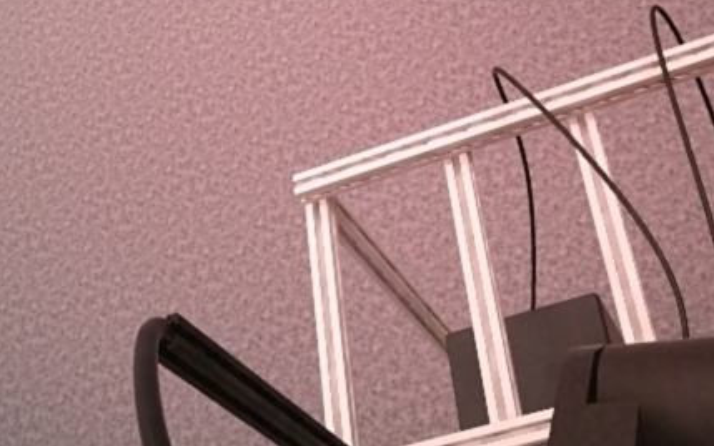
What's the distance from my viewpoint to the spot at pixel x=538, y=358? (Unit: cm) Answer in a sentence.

The estimated depth of the spot at pixel x=538, y=358 from the camera is 115 centimetres.

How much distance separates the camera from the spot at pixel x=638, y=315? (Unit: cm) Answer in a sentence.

In this image, the depth of the spot at pixel x=638, y=315 is roughly 83 centimetres.

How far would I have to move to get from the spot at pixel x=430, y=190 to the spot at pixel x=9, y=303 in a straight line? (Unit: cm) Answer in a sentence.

Measured point to point, the spot at pixel x=430, y=190 and the spot at pixel x=9, y=303 are 74 centimetres apart.

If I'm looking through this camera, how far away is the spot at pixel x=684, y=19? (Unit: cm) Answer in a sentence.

From the viewpoint of this photo, the spot at pixel x=684, y=19 is 168 centimetres away.

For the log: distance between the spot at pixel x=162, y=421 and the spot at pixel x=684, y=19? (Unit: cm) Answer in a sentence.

Taking depth into account, the spot at pixel x=162, y=421 and the spot at pixel x=684, y=19 are 135 centimetres apart.

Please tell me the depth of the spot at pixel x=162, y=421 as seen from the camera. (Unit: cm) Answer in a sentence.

As far as I can tell, the spot at pixel x=162, y=421 is 51 centimetres from the camera.

